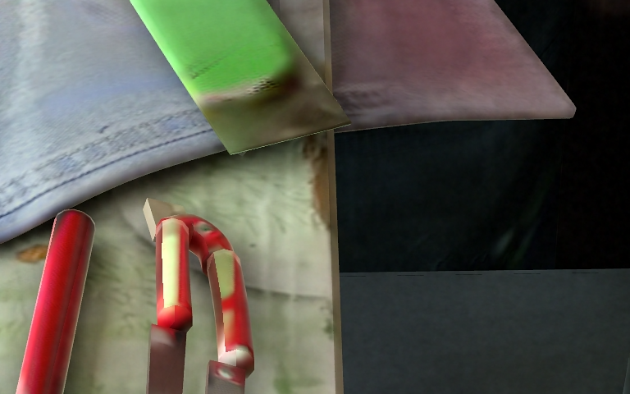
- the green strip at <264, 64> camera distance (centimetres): 65.5
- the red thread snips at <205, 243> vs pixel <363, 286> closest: red thread snips at <205, 243>
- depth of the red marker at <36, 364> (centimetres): 55.4
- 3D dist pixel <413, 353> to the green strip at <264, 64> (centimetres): 57.0
